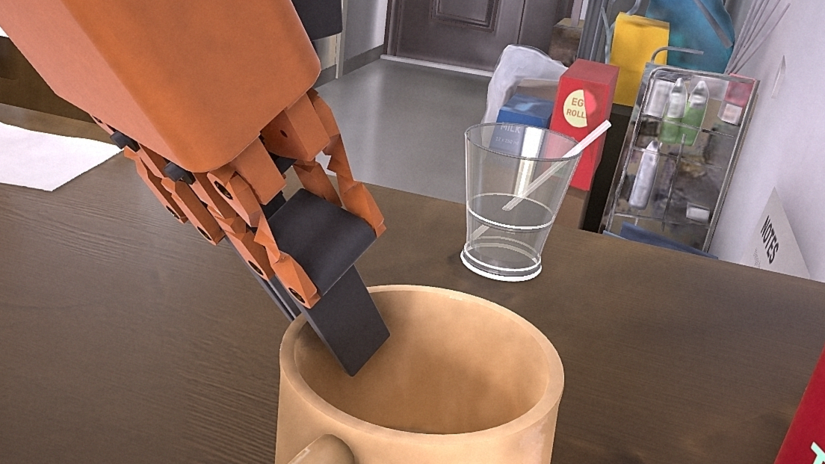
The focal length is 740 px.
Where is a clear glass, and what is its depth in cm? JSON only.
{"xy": [498, 181], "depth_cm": 50.9}
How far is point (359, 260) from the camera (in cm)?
55.8
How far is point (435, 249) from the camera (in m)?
0.587
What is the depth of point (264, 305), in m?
0.485
